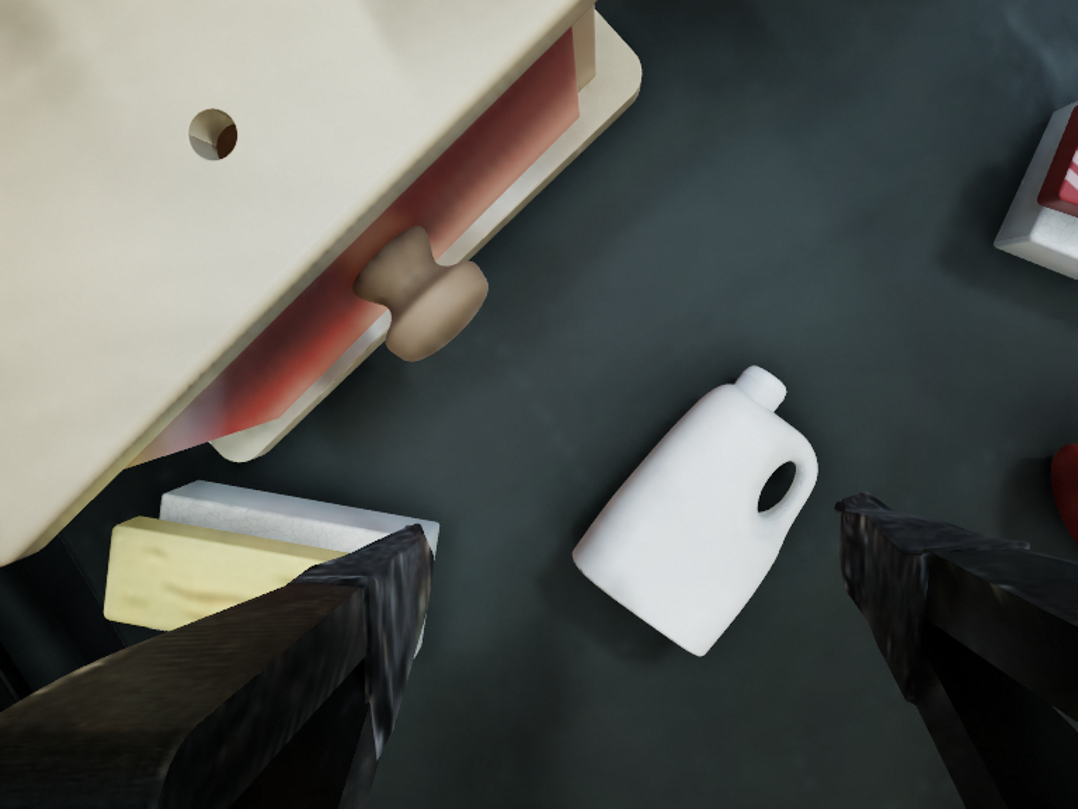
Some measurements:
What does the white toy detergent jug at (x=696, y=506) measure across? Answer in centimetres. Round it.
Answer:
4
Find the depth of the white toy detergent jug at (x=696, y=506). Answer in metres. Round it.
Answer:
0.21
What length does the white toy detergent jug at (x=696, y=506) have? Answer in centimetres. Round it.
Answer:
6
